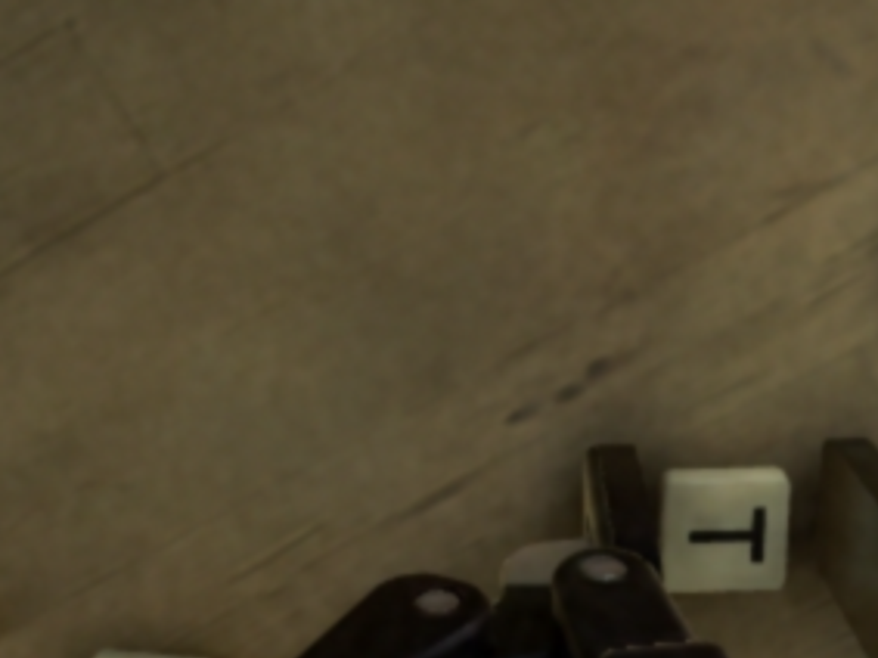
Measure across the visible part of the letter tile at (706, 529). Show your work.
Actual size ≈ 1.9 cm
Edge pixels: (661, 529), (787, 529)
Apparent size = 787 - 661 = 126 px
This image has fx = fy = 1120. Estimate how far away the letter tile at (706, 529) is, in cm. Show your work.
Distance from the camera = focal length × actual size / apparent size = 1120 × 1.9 / 126 = 16.9 cm
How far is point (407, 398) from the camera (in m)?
0.166
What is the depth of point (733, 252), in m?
0.160
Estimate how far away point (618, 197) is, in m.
0.158
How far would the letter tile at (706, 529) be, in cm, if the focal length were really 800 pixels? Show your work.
Distance from the camera = focal length × actual size / apparent size = 800 × 1.9 / 126 = 12.1 cm
